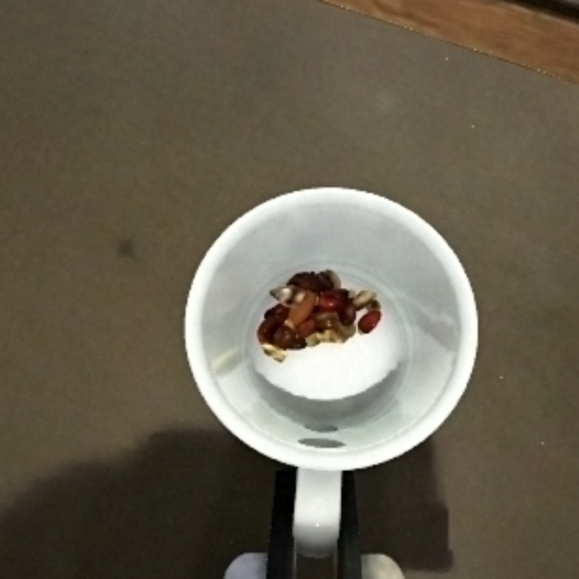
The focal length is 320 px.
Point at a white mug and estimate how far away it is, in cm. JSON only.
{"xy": [426, 311], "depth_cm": 12.6}
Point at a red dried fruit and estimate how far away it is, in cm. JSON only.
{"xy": [334, 302], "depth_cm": 15.6}
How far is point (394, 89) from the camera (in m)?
0.227
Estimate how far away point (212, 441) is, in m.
0.169
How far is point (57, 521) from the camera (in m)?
0.159
